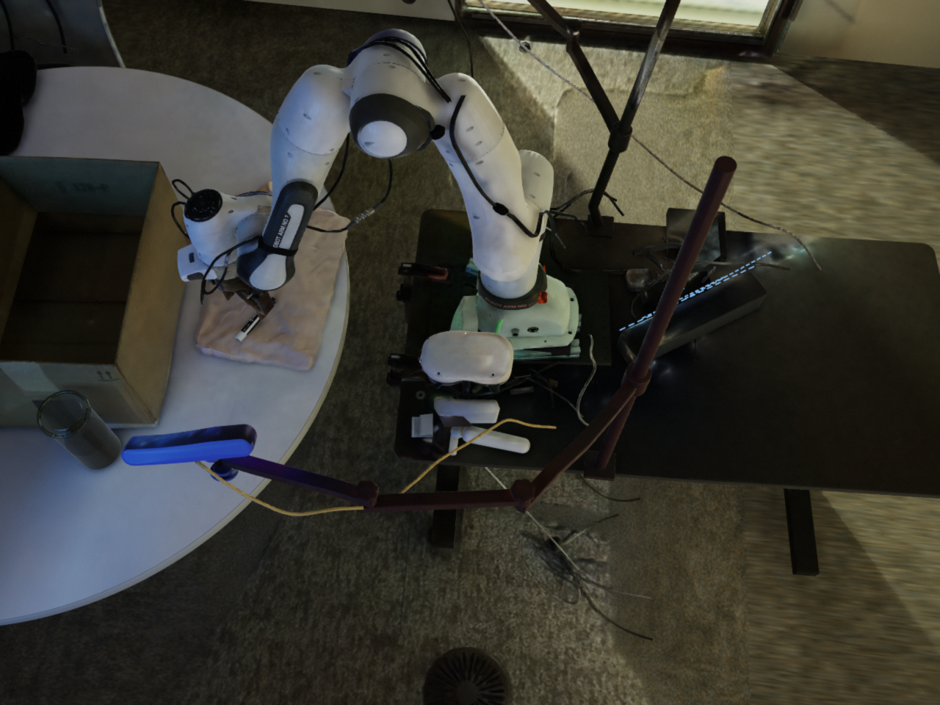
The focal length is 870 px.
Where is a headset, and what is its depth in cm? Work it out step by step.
Pixel: (462, 360)
Endpoints: (429, 379), (496, 333)
Span in pixels = √((496 − 429)² + (379 − 333)²) = 81 px
Real span ≈ 15.5 cm
Distance from the camera = focal length × real span / span in pixels = 870 × 15.5 / 81 = 166.5 cm
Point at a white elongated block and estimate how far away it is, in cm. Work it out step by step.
Pixel: (460, 416)
Endpoints: (442, 424), (498, 406)
Span in pixels = √((498 − 442)² + (424 − 406)²) = 59 px
Real span ≈ 11.5 cm
Distance from the camera = focal length × real span / span in pixels = 870 × 11.5 / 59 = 169.6 cm
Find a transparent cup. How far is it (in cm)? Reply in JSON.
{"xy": [103, 444], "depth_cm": 165.3}
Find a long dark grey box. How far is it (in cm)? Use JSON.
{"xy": [694, 320], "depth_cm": 179.5}
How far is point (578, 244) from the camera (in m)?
1.96
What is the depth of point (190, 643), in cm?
224.4
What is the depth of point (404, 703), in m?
2.19
